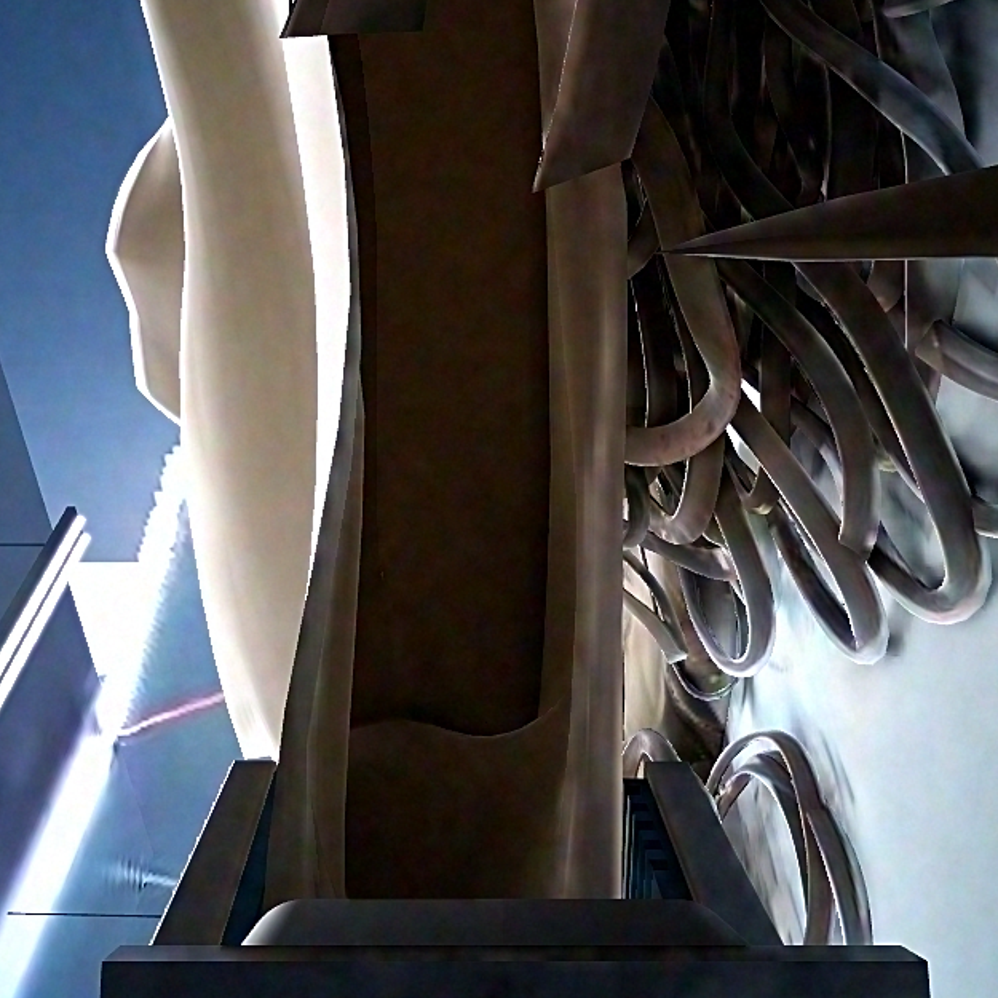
Q: Is the brown bag straps at pixel <899, 419> still farther away than 100 millimetres along the line the tool tip is pointing?
[A] Yes
[B] No
A: [A] Yes
Q: left/right distance from the fingertips to the brown bag straps at pixel <899, 419>
[A] 175 millimetres to the right
[B] 175 millimetres to the left
A: [A] 175 millimetres to the right
